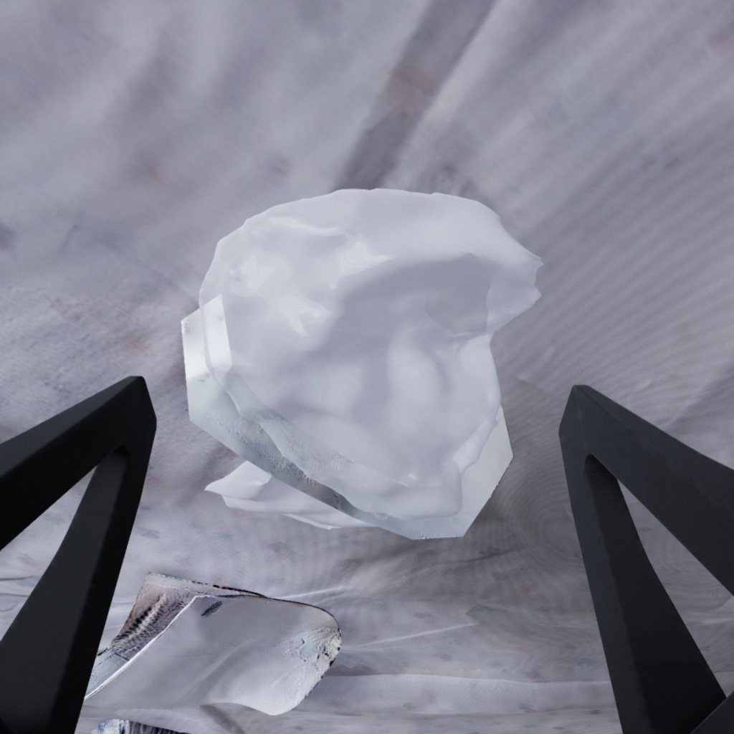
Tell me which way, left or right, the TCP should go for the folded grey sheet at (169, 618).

Confirmed: left.

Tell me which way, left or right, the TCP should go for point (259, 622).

Confirmed: left.

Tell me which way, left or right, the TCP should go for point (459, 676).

Confirmed: right.

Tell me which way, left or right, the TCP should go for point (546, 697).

Confirmed: right.

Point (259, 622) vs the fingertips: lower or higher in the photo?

Point (259, 622) is lower in the photo.

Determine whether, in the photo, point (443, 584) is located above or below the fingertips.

Point (443, 584) appears below the fingertips in the photo.

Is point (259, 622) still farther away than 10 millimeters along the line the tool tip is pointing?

Yes.

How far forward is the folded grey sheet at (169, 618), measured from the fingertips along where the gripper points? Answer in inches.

1.1 inches from the fingertips.

